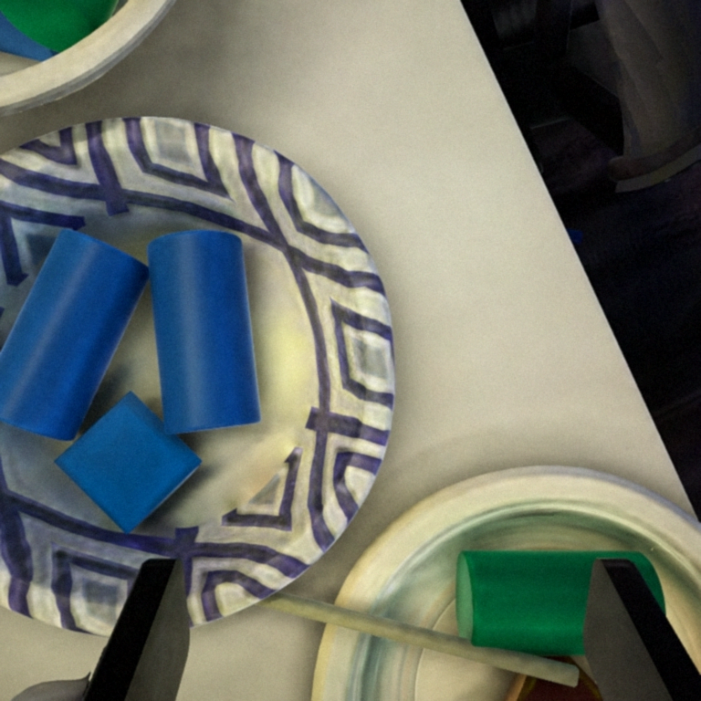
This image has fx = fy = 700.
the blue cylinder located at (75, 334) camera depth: 8in
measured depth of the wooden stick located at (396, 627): 8in
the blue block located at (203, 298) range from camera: 8in
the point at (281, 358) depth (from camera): 9in
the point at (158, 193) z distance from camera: 9in
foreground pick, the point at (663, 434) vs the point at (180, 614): The point at (180, 614)
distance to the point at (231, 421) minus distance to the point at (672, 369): -32in
